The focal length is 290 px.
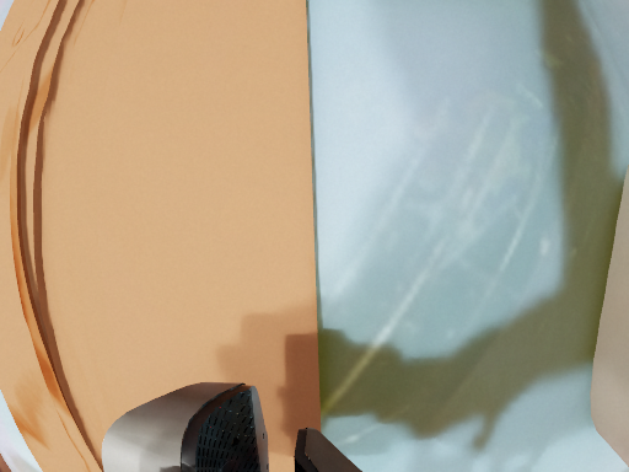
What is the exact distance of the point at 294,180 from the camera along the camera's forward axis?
0.085m

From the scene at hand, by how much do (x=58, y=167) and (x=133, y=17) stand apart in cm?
7.2

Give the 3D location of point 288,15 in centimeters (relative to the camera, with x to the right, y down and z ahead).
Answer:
(-0.9, -7.7, 8.1)

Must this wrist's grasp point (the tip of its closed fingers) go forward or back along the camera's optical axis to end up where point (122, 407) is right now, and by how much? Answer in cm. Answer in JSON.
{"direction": "forward", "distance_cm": 1.8}

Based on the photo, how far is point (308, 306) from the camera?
8.8 cm

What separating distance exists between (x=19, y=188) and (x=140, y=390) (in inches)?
4.37

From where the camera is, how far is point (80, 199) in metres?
0.088

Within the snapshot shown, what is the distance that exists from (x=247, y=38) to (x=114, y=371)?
0.457 feet

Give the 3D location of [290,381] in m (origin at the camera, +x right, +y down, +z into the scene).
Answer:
(-0.008, 0.049, 0.089)

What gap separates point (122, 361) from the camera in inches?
3.63

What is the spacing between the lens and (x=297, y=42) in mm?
83

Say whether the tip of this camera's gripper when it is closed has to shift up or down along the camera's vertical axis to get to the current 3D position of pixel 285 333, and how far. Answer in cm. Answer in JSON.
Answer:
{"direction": "up", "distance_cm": 3.1}

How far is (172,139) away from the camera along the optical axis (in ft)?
0.281

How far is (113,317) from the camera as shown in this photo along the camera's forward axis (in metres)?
0.091

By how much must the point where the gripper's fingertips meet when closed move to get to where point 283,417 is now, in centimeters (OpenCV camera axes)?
(-0.2, 0.3, 1.5)

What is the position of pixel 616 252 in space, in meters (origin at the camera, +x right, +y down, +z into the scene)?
(0.140, 0.008, 0.082)

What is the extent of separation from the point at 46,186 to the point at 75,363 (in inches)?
3.18

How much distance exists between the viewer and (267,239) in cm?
8.6

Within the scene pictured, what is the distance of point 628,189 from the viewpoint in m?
0.079

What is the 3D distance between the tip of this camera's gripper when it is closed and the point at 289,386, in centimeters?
1.8

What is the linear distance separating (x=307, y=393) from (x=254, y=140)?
85mm

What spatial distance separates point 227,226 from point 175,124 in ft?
0.132
